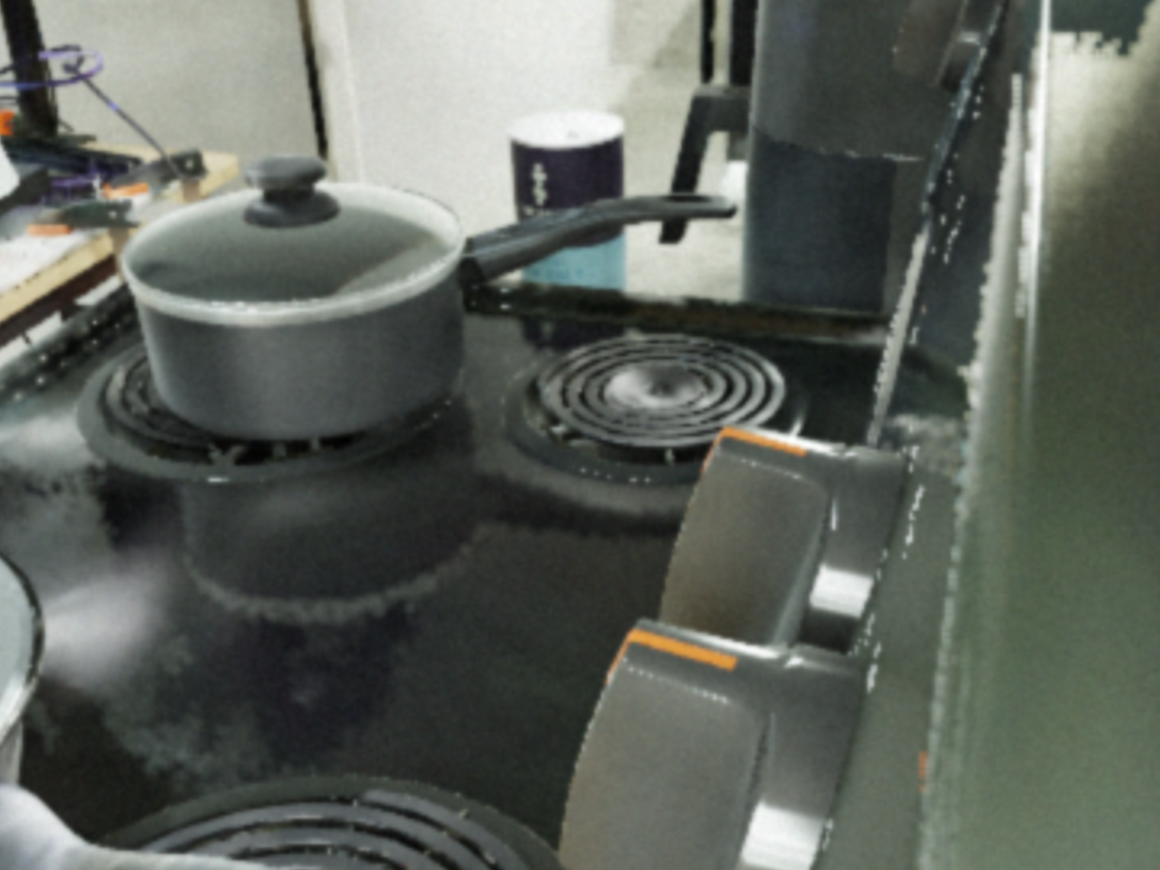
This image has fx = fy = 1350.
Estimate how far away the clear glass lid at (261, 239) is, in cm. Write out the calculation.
Actual size ≈ 19.2 cm
Opposite edges: (128, 239), (465, 239)
Size in the image = 465 - 128 = 337 px
Distance = focal length · actual size / size in the image = 1350 · 19.2 / 337 = 76.9 cm
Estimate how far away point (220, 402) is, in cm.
73.3
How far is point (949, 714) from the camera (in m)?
0.132
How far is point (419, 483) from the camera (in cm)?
73.5
